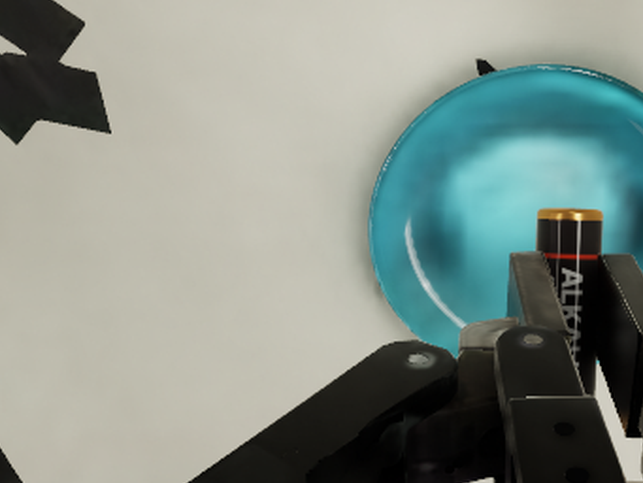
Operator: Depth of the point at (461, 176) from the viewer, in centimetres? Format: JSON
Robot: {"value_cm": 23.8}
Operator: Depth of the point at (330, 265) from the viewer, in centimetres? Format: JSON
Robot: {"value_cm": 25.7}
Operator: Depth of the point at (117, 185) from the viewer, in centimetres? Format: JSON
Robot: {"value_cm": 25.5}
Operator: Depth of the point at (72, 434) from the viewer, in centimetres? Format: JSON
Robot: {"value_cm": 29.2}
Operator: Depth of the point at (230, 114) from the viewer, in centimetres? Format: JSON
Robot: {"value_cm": 24.3}
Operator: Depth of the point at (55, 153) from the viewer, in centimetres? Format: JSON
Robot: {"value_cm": 25.4}
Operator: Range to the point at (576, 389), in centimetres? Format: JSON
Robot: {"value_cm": 11.1}
